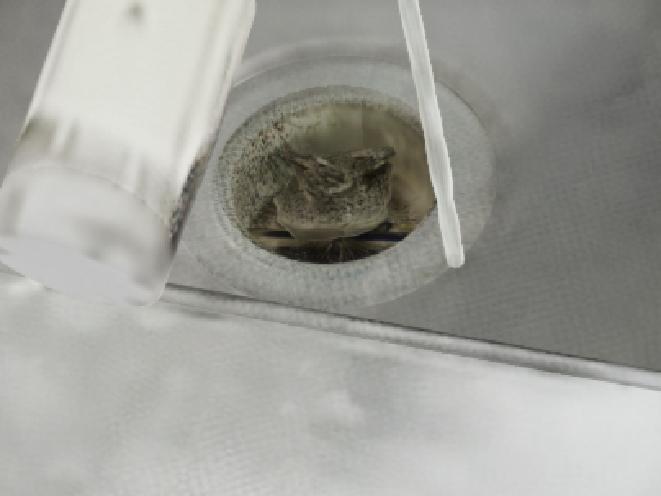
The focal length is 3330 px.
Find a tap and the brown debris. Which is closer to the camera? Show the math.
Tap: at (134, 185), depth ≈ 56.3 cm
Brown debris: at (336, 182), depth ≈ 96.6 cm
Depths: 56.3 < 96.6
Closer: tap
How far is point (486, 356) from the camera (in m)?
0.771
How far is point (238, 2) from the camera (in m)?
0.580
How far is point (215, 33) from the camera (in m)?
0.575
